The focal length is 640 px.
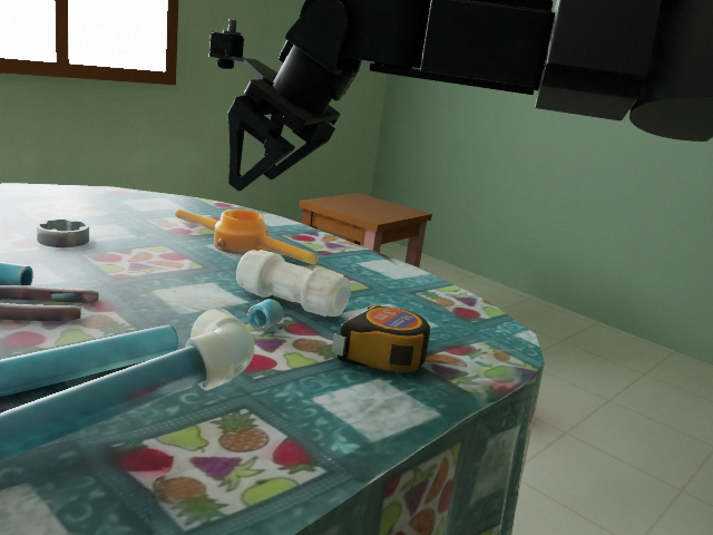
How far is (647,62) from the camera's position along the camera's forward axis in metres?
0.500

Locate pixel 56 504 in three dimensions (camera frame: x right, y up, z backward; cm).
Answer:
(-14.1, -11.1, -30.1)

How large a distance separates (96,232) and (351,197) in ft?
6.152

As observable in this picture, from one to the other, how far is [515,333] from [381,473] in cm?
25.7

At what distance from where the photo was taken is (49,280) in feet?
1.821

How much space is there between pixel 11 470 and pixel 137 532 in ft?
0.262

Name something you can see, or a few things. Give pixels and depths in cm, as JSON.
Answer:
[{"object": "wooden stool", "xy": [386, 220], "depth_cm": 225.6}, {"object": "blue pipe stub", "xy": [259, 315], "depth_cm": 51.8}, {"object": "brown handled pliers", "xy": [17, 293], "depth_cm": 50.6}, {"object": "long blue pipe", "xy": [64, 360], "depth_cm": 39.3}, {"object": "white pipe coupling", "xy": [266, 269], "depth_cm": 56.1}]

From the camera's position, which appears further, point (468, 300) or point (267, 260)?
point (468, 300)

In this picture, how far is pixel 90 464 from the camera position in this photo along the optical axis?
1.085 ft

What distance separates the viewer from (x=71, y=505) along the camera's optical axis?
301mm

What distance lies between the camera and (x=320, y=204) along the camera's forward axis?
2361 mm

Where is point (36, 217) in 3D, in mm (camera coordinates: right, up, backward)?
(-360, 56, -721)

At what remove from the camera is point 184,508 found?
1.011 feet

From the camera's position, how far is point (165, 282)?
58.4cm

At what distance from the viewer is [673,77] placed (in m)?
0.500

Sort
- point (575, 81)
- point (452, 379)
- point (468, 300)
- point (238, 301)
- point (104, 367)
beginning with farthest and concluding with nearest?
point (468, 300)
point (238, 301)
point (575, 81)
point (452, 379)
point (104, 367)

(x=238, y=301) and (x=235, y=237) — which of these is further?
(x=235, y=237)

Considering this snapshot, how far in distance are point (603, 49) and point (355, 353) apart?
1.011 feet
